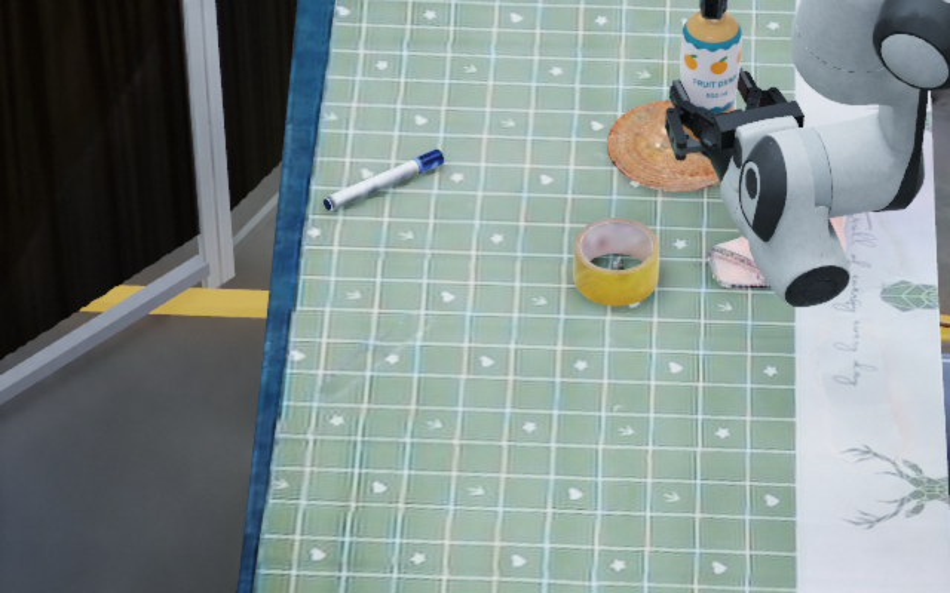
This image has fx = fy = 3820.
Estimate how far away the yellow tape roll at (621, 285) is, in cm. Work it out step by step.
Actual size ~ 8.9 cm
Edge pixels: (574, 261), (658, 261)
Apparent size = 658 - 574 = 84 px
Distance from the camera = focal length * actual size / apparent size = 3820 * 8.9 / 84 = 404.7 cm
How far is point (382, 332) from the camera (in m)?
4.050
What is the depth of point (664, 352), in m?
4.024
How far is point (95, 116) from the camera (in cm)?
483.4
